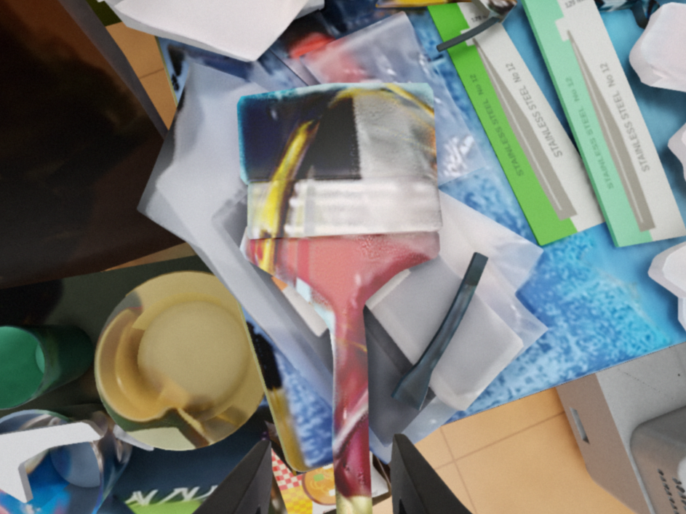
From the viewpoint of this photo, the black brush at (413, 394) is 20 centimetres away.
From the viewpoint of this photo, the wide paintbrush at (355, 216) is 20 centimetres away.
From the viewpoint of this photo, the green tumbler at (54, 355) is 42 centimetres away.
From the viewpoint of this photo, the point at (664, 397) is 70 centimetres away.
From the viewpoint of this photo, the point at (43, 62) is 20 centimetres away.
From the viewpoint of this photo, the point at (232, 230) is 22 centimetres away.
